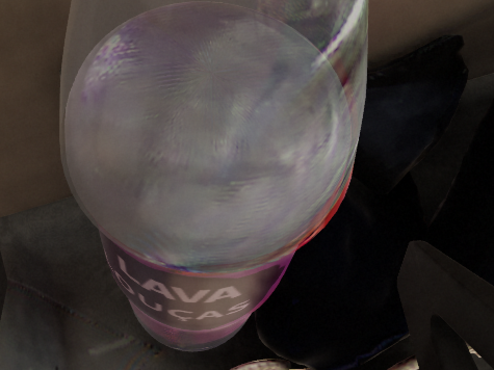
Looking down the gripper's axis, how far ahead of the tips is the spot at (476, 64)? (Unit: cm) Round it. 13 centimetres
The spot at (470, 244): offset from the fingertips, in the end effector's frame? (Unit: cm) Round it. Right: 10 centimetres, down: 5 centimetres, forward: 5 centimetres
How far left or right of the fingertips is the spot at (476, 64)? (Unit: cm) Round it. Right: 13 centimetres
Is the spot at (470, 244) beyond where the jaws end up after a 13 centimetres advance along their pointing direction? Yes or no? No
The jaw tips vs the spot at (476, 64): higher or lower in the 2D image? Lower
